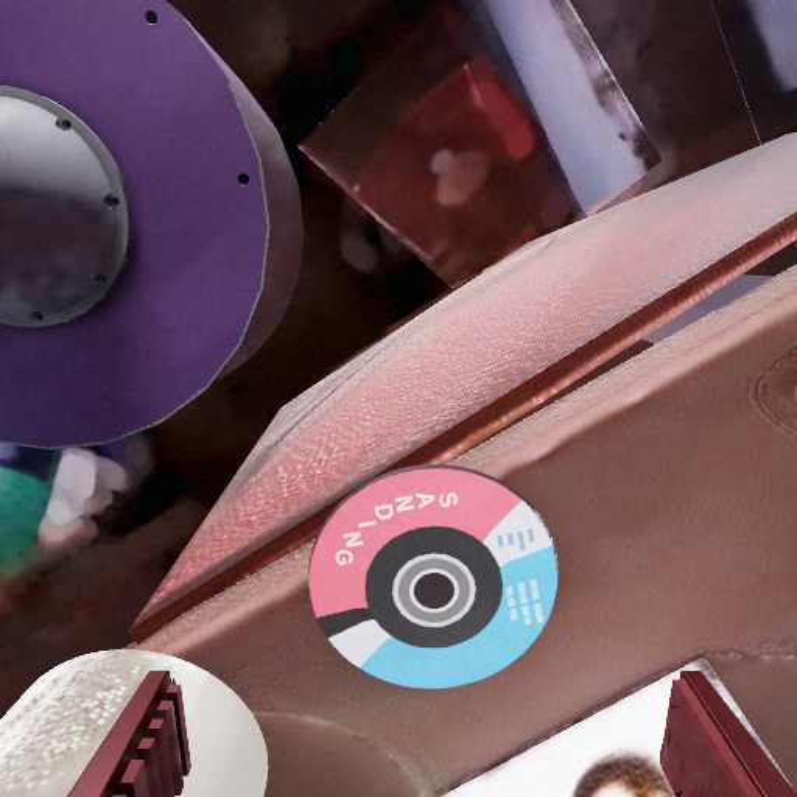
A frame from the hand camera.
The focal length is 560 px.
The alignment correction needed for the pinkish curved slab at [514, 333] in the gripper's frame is 8cm right and 3cm up.
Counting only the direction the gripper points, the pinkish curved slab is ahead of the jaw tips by 31cm.
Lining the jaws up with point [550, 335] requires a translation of 9cm right and 3cm up.
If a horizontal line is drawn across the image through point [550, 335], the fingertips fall below it.
